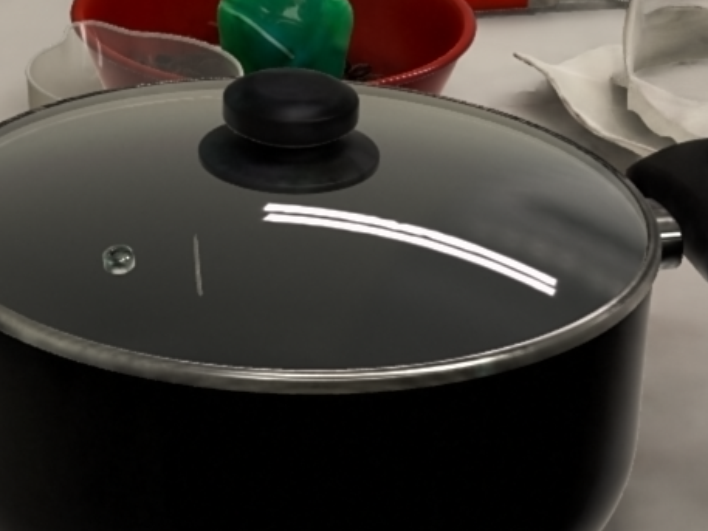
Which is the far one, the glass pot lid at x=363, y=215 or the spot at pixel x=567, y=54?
the spot at pixel x=567, y=54
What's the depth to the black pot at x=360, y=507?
It's roughly 1.53 metres from the lens.
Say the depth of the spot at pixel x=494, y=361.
The depth is 1.53 metres.
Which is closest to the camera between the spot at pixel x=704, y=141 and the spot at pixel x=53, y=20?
The nearer one is the spot at pixel x=704, y=141.
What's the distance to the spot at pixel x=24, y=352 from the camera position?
About 1.54 metres from the camera.
